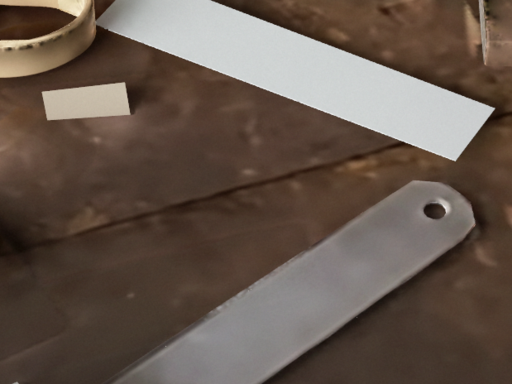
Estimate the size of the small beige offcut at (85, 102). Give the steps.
True span ≈ 2.3 cm
Edges: (44, 107), (127, 98)
Span in the image = sqrt((127 - 44)^2 + (107 - 98)^2) = 83 px
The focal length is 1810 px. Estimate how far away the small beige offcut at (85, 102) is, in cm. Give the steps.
Depth = focal length * true span / span in the image = 1810 * 2.3 / 83 = 50.2 cm
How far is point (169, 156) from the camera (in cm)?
49.9
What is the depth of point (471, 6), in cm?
53.9
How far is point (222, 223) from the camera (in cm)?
48.2
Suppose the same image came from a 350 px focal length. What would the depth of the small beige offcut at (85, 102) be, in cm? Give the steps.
Depth = focal length * true span / span in the image = 350 * 2.3 / 83 = 9.7 cm
